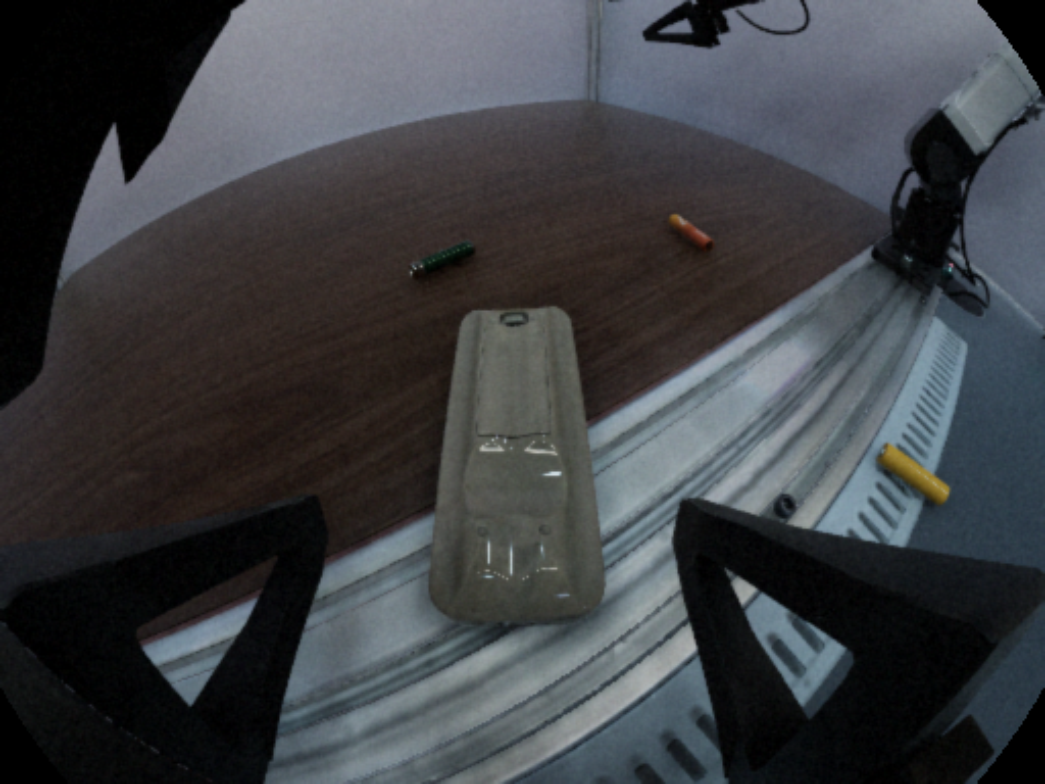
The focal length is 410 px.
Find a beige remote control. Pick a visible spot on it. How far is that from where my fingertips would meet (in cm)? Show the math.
Where the fingertips would meet: at (494, 529), depth ≈ 9.1 cm
Beige remote control: at (486, 560), depth ≈ 10.0 cm
Forward = object depth − fingertip depth = 10.0 − 9.1 = 0.9 cm
Right of the fingertips ≈ -0.3 cm
Down from the fingertips ≈ 1.2 cm
Total distance = √(forward² + right² + down²) = √(0.9² + (-0.3)² + 1.2²) = 1.5 cm
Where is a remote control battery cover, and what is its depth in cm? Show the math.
Pixel: (527, 405)
Opposite edges: (481, 377), (546, 377)
Size in pixels = 546 − 481 = 65 px
True size ≈ 2.3 cm
Depth = focal length × true size / size in pixels = 410 × 2.3 / 65 = 14.5 cm
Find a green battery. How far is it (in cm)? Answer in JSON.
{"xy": [427, 268], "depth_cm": 23.1}
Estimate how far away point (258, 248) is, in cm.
29.3
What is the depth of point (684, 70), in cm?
58.8
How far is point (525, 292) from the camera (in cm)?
22.1
